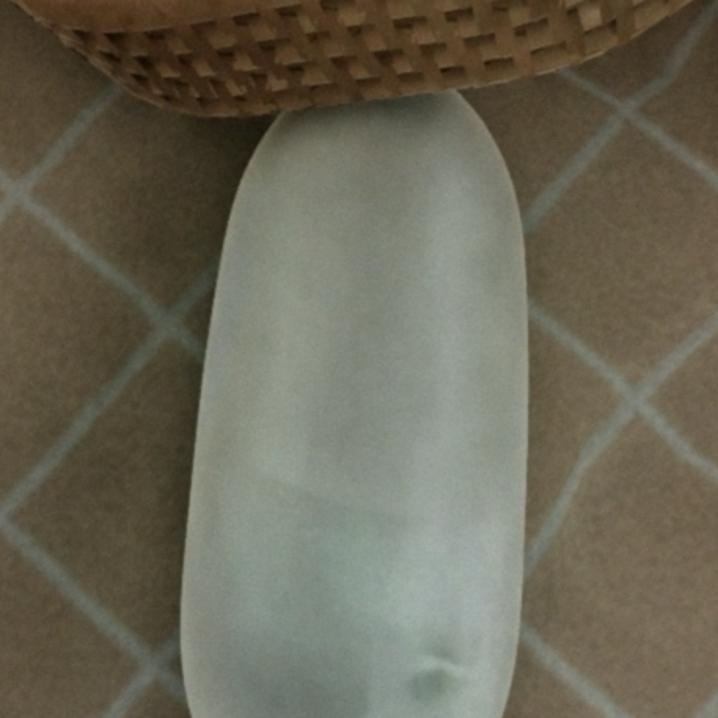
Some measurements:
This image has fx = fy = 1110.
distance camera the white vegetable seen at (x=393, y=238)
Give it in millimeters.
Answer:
approximately 160 millimeters
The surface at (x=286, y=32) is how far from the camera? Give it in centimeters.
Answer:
approximately 15.1 centimeters
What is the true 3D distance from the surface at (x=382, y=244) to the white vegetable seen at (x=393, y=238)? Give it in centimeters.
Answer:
approximately 0.2 centimeters
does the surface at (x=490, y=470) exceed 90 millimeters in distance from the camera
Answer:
yes
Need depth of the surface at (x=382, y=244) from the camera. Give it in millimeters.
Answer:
approximately 160 millimeters
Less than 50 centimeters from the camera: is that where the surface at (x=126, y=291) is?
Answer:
yes
